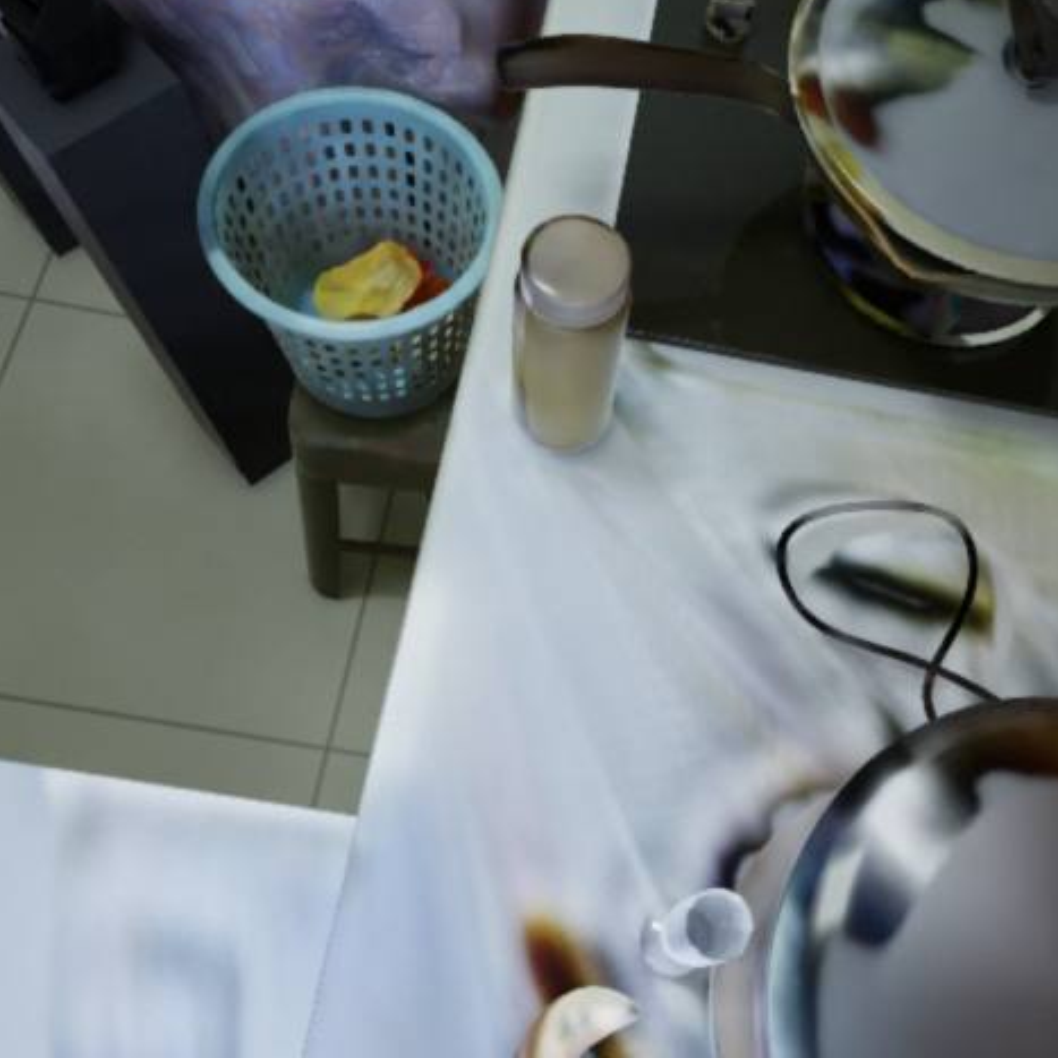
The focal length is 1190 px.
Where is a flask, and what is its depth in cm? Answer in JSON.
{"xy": [567, 404], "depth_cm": 80.3}
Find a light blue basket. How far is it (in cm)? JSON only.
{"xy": [284, 316], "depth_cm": 107.8}
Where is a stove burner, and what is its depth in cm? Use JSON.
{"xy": [945, 304], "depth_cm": 89.2}
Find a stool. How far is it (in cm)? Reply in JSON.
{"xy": [350, 440], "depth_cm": 132.0}
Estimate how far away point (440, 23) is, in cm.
122.0
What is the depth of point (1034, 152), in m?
0.79
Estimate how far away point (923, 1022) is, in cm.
52.4
